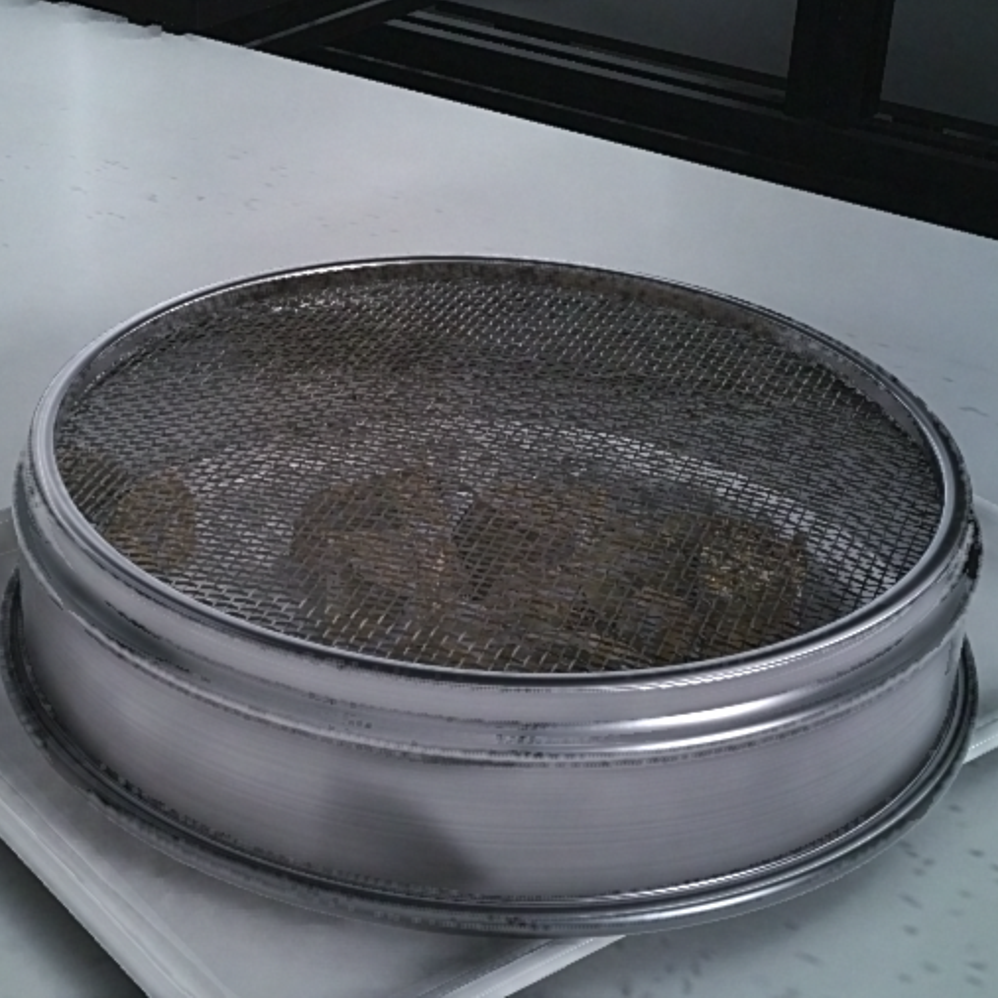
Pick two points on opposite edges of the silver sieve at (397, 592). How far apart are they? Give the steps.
Physical size: about 18.1 cm
Edges: (10, 578), (968, 613)
Size in the image = sqrt((968 - 10)^2 + (613 - 578)^2) = 959 px
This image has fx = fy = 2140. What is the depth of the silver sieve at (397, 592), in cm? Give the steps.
Distance from the camera = focal length * physical size / size in the image = 2140 * 18.1 / 959 = 40.4 cm
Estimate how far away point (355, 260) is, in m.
0.522
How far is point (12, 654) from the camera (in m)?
0.440
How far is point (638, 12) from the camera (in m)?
1.016
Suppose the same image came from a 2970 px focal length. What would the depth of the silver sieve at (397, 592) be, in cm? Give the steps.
Distance from the camera = focal length * physical size / size in the image = 2970 * 18.1 / 959 = 56.1 cm
